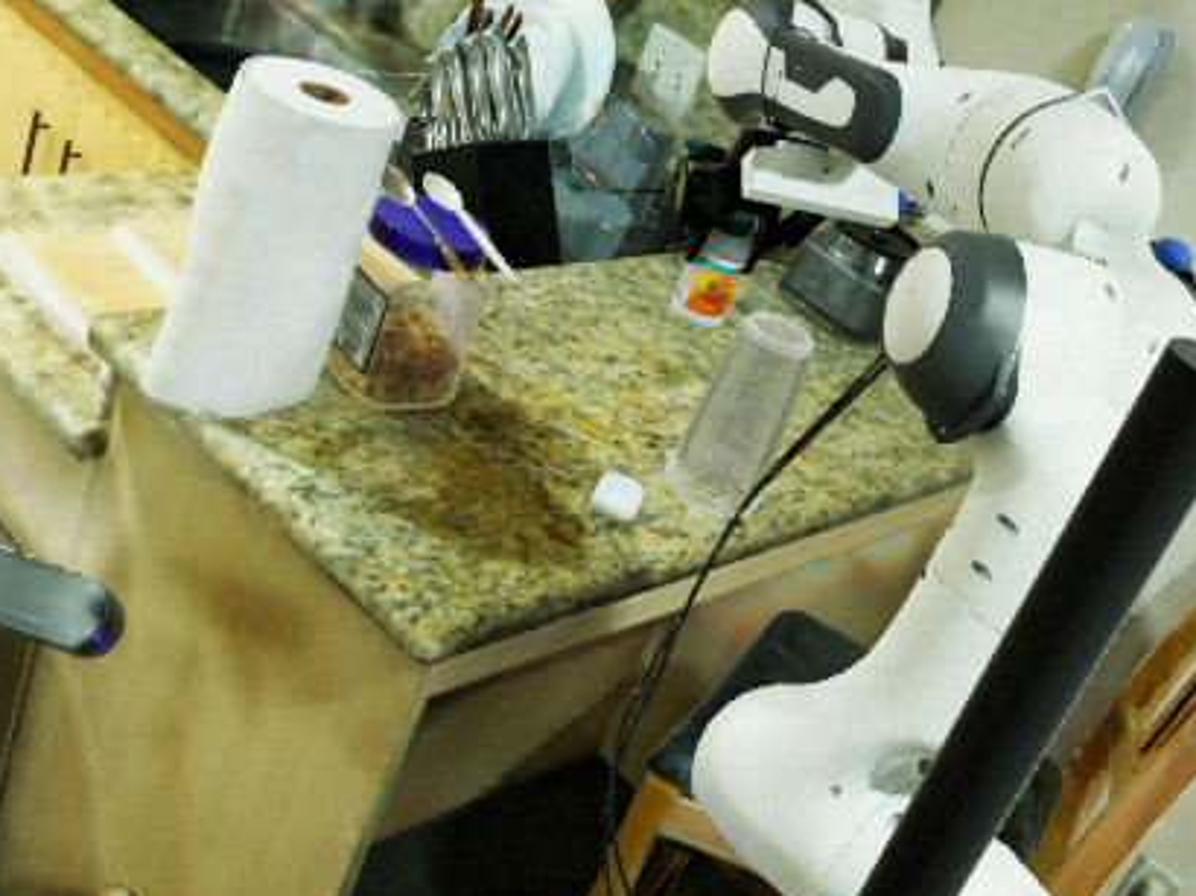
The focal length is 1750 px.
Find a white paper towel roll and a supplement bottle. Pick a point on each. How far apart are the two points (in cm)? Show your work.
White paper towel roll: at (269, 199), depth ≈ 147.2 cm
Supplement bottle: at (719, 261), depth ≈ 155.7 cm
Gap across the image ≈ 38.4 cm
Depth gap = 155.7 − 147.2 = 8.5 cm
Distance = √(gap across the image² + depth gap²) = √(38.4² + 8.5²) = 39.3 cm
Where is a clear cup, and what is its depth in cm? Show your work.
Pixel: (751, 372)
Edge pixels: (693, 504), (797, 324)
Size in pixels = √((797 − 693)² + (504 − 324)²) = 208 px
True size ≈ 20.2 cm
Distance from the camera = focal length × true size ÷ size in pixels = 1750 × 20.2 ÷ 208 = 170.0 cm
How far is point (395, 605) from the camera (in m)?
1.411
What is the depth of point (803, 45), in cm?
121.0
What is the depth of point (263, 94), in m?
1.460
